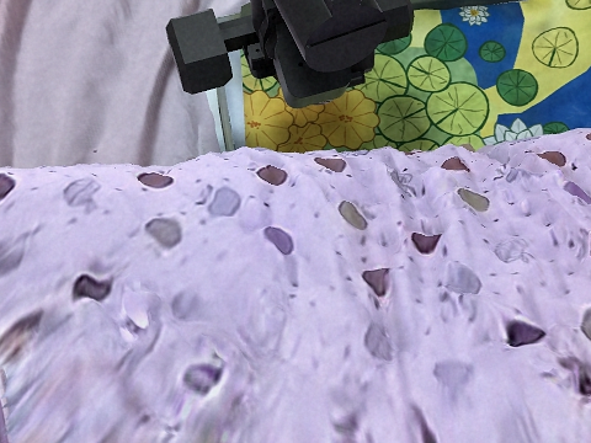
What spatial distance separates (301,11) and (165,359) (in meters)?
0.24

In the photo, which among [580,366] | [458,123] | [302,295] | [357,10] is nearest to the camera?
[580,366]

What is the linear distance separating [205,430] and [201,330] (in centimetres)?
5.3

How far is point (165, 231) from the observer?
0.51 meters

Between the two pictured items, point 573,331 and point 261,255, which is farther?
point 261,255

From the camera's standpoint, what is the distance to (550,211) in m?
0.54

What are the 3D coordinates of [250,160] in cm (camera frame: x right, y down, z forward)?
(-2.8, -3.8, 56.1)

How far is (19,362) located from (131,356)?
55 millimetres

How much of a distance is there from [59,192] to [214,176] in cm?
9.1

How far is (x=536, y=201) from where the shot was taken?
0.55m

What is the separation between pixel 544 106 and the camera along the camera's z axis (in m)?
0.83

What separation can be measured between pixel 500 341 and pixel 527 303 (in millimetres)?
30

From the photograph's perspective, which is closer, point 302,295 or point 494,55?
point 302,295

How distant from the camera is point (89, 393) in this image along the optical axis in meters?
0.44

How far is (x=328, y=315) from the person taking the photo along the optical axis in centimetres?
48.2

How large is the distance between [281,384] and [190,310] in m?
0.06

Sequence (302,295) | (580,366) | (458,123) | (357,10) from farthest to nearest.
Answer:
1. (458,123)
2. (357,10)
3. (302,295)
4. (580,366)

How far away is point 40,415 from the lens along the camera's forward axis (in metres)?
0.43

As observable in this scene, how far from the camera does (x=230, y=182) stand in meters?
0.54

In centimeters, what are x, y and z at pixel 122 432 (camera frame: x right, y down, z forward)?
(-8.3, 10.1, 43.4)

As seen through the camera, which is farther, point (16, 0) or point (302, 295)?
point (16, 0)

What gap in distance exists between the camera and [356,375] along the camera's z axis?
46.1cm

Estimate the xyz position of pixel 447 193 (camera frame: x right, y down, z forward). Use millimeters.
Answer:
(91, -17, 551)
